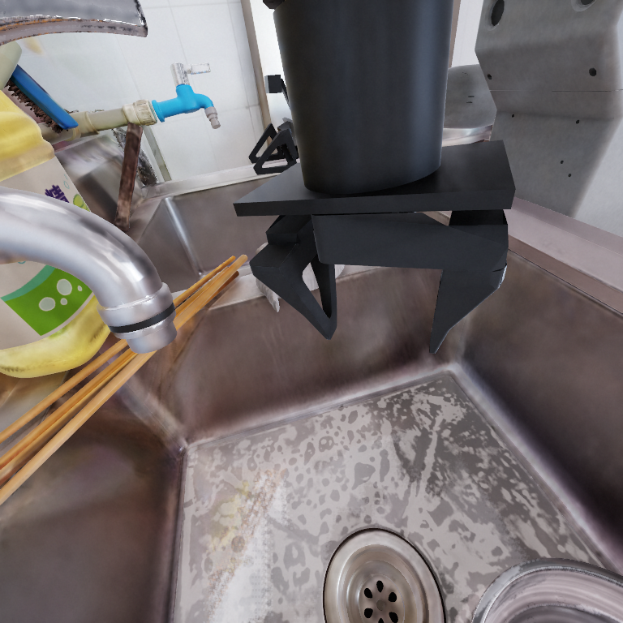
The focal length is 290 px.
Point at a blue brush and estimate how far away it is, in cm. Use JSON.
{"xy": [42, 108], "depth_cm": 36.7}
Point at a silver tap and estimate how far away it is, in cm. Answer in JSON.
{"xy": [34, 235], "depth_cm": 6.9}
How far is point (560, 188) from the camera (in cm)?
39.1
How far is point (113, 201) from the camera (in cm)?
52.9
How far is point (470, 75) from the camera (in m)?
0.528
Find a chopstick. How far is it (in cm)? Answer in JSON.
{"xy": [83, 414], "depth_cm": 20.3}
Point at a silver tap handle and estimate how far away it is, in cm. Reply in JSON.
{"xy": [182, 78], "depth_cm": 46.1}
